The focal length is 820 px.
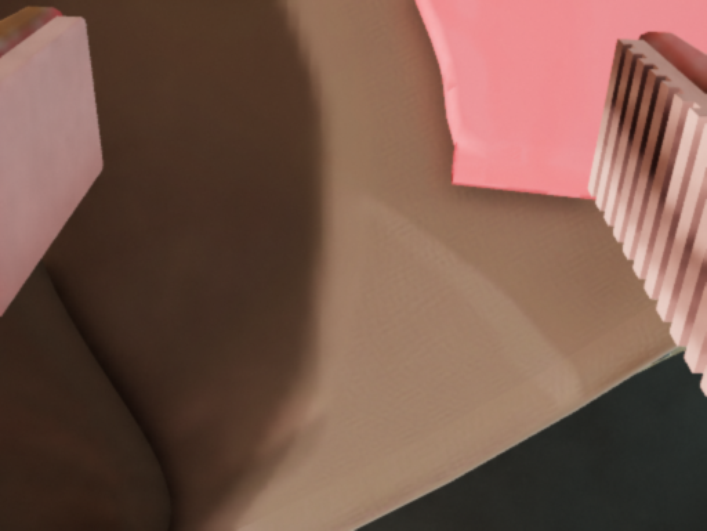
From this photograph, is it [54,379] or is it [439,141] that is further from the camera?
[439,141]

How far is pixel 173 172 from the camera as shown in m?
0.263

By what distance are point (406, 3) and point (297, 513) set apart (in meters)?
0.168

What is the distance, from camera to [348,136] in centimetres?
26.6

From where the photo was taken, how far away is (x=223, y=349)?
25.9 cm

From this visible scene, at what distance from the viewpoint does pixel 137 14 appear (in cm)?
26.8

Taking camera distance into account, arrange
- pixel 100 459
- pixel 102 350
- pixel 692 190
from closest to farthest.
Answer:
pixel 692 190 → pixel 100 459 → pixel 102 350

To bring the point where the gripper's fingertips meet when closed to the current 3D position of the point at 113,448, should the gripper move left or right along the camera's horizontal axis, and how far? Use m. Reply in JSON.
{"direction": "left", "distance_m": 0.068}

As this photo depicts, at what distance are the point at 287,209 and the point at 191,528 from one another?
104 mm

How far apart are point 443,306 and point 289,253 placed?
0.171 feet

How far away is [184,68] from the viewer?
0.267 meters

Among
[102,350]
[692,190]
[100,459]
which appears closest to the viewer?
[692,190]

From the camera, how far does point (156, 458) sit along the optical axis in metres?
0.255

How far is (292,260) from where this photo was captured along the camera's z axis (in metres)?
0.262

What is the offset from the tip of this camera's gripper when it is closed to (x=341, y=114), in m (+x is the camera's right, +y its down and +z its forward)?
(-0.003, -0.027, 0.161)

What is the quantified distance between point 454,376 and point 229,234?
8.5 centimetres

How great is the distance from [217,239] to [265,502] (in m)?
0.084

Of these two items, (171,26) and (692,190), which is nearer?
(692,190)

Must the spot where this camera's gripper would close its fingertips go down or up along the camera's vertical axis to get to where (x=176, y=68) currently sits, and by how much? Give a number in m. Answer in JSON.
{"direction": "up", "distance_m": 0.041}

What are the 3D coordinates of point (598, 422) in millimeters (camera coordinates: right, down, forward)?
(259, 166, 868)

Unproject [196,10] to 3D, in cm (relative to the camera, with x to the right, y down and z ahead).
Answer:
(-5.1, -8.3, 26.9)

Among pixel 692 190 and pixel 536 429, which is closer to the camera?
pixel 692 190

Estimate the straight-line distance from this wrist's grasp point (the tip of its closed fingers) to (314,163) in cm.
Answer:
16.0

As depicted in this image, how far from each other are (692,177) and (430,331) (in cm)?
18.9

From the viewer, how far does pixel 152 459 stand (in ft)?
0.819

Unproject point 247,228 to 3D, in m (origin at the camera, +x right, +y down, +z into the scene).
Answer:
(-0.034, -0.012, 0.262)

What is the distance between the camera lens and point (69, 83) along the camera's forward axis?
91 millimetres
